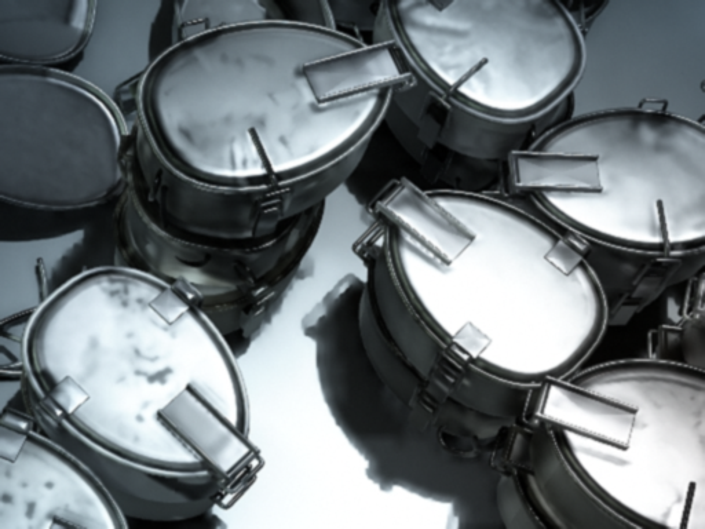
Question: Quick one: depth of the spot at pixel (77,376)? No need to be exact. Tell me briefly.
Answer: 1.1 m, roughly.

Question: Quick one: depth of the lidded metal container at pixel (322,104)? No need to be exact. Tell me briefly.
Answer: Estimated at 1.2 m.

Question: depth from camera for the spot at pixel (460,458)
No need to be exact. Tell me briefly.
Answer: 1.3 m from the camera.

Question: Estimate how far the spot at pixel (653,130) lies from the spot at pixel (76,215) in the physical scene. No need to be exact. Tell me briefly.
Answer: roughly 0.4 m

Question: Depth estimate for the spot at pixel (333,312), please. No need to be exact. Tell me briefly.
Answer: The depth is 1.3 m.

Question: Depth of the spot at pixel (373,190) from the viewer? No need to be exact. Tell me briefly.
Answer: 1.4 m from the camera.

